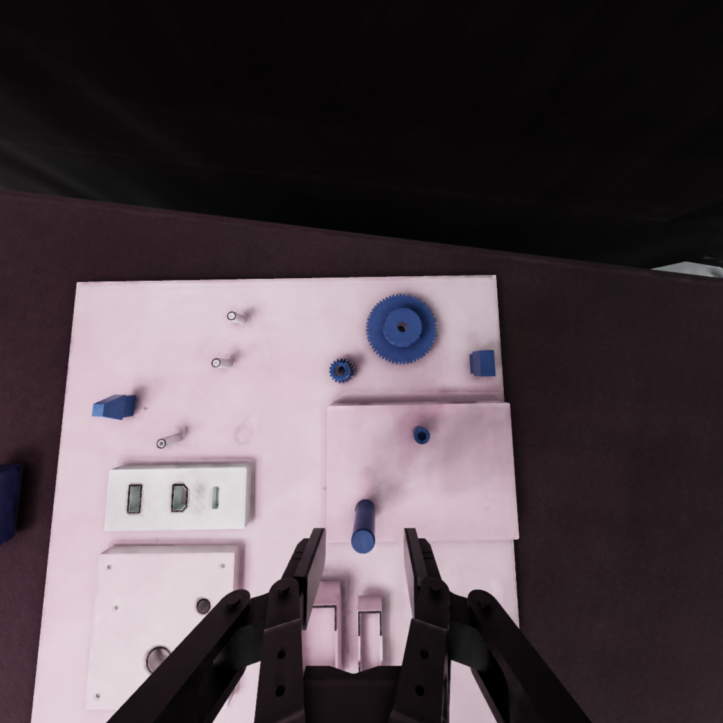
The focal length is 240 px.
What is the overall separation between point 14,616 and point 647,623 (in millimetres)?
525

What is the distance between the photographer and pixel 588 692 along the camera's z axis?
20.1 centimetres

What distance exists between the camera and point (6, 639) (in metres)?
0.237

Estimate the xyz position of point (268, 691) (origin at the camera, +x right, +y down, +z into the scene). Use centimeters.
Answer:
(-2.5, 9.0, 7.5)

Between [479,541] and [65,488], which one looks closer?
[479,541]

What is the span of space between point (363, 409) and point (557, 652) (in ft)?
0.835

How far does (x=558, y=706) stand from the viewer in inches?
2.76

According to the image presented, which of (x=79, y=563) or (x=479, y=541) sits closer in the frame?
(x=479, y=541)

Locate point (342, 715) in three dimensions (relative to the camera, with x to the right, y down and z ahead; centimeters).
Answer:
(-0.4, 9.6, 7.3)

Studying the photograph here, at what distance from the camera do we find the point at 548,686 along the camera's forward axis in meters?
0.074

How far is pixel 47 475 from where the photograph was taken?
0.239 metres

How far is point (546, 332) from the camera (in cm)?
20.9

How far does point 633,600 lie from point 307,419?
0.312 m

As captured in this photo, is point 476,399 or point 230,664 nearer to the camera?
point 230,664

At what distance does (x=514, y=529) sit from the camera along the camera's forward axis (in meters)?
0.188

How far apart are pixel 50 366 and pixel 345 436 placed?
27.9 cm

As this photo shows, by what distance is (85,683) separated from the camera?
0.737ft
